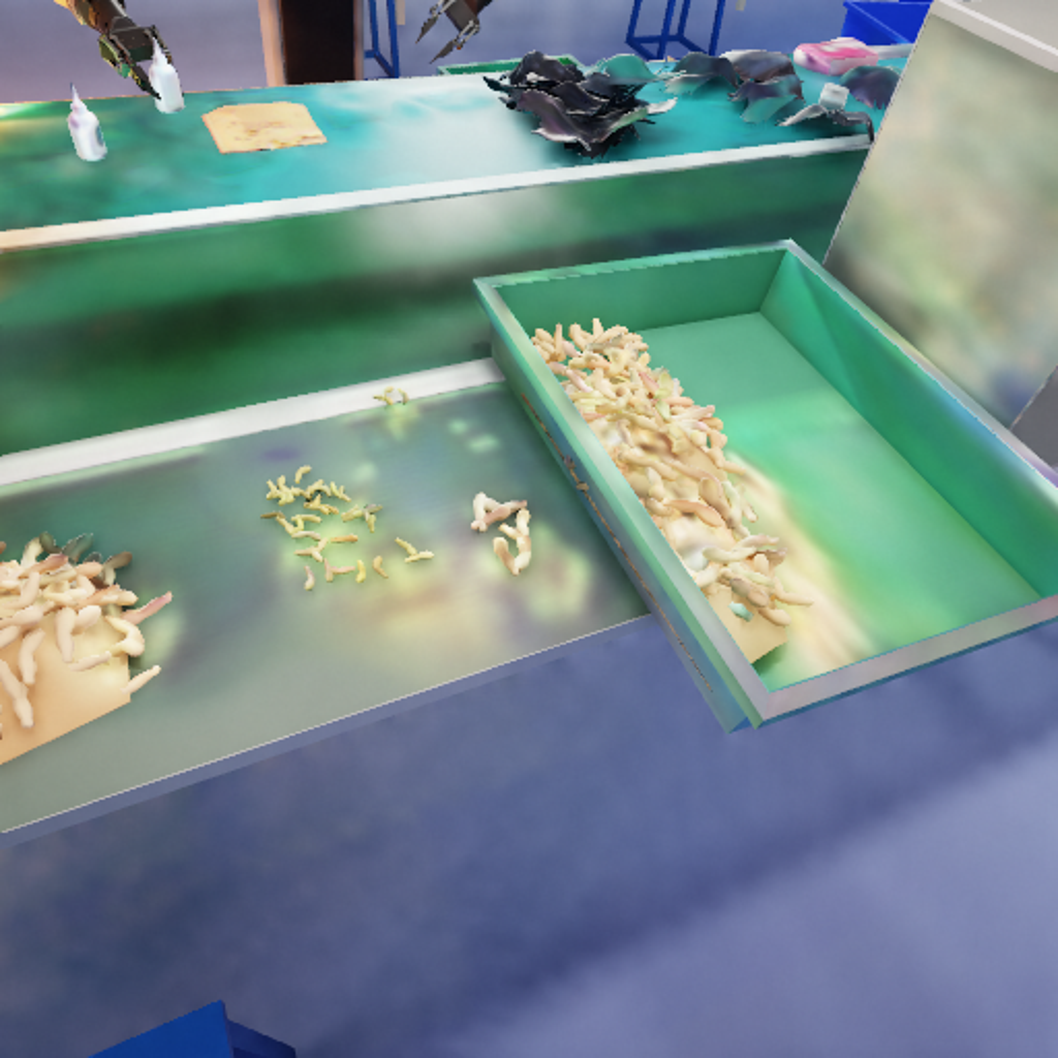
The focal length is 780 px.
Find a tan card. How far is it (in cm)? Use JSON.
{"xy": [232, 125], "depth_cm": 125.4}
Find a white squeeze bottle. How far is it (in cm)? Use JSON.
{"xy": [170, 94], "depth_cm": 115.8}
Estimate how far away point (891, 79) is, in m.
1.562
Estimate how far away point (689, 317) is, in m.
1.002
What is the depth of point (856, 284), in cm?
92.2
